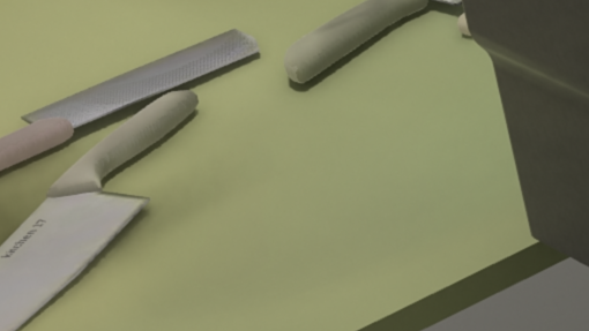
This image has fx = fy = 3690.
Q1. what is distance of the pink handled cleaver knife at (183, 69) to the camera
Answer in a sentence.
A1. From where the picture was taken, the pink handled cleaver knife at (183, 69) is about 2.34 metres away.

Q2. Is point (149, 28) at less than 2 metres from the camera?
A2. No.

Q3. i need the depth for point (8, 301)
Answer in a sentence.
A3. The estimated depth of point (8, 301) from the camera is 2.11 metres.

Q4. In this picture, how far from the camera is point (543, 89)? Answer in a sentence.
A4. Point (543, 89) has a depth from the camera of 1.89 metres.

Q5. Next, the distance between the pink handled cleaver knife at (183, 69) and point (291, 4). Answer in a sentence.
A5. Taking depth into account, the pink handled cleaver knife at (183, 69) and point (291, 4) are 0.11 metres apart.

